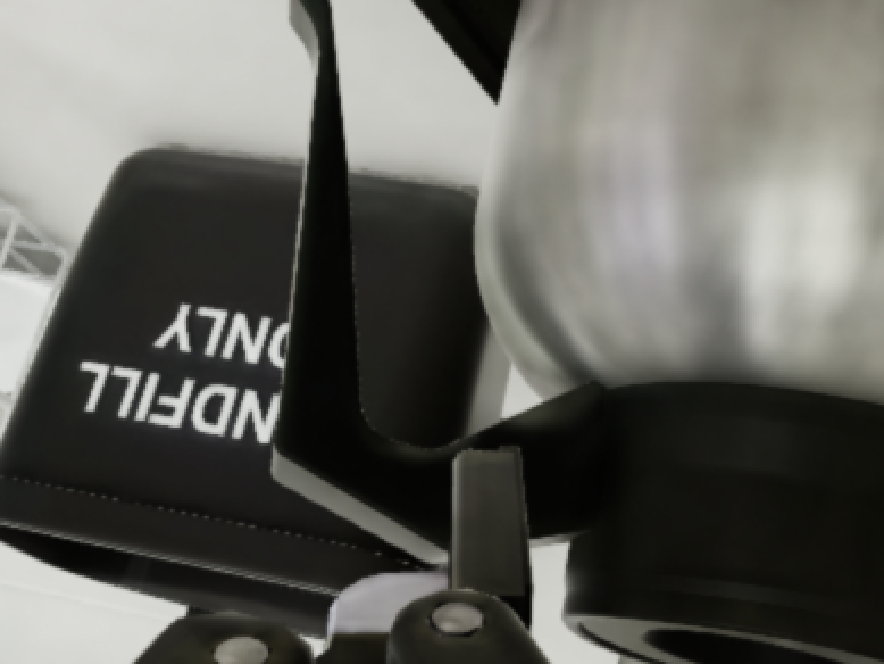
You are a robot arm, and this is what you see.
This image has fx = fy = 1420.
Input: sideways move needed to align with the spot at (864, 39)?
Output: Lining my fingers up with the spot at (864, 39) takes a sideways move of 44 millimeters right.
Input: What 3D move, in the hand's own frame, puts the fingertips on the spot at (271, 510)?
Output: In gripper coordinates, the offset from the fingertips to the spot at (271, 510) is 98 millimeters left, 144 millimeters down and 282 millimeters forward.
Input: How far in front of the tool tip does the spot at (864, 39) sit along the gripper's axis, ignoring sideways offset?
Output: Measured along the approach axis, the fingertips are short of the spot at (864, 39) by 115 millimeters.
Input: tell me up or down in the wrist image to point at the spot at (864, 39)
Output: Judging by the wrist camera, the tool tip reaches alignment with the spot at (864, 39) by moving up.
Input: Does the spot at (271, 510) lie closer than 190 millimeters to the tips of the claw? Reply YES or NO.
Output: NO
